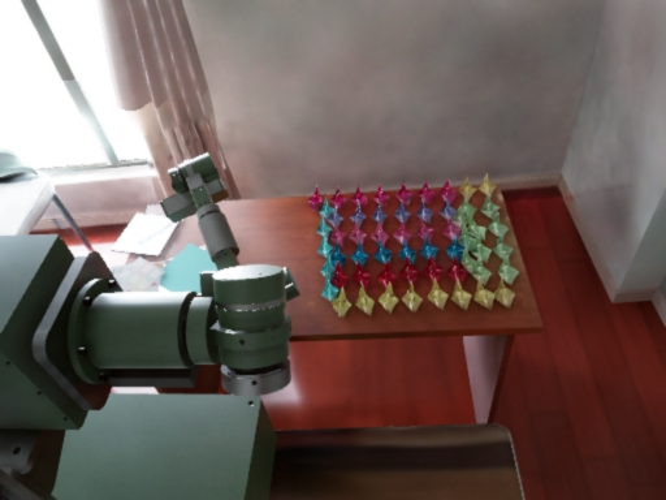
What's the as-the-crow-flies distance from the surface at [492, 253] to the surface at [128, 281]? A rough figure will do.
Estimated: 3 feet.
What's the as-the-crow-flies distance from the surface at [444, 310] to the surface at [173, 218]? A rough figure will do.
Estimated: 2 feet.
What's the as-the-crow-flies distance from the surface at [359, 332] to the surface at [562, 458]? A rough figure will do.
Estimated: 3 feet.
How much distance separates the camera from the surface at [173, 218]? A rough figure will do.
Looks like 4 feet.
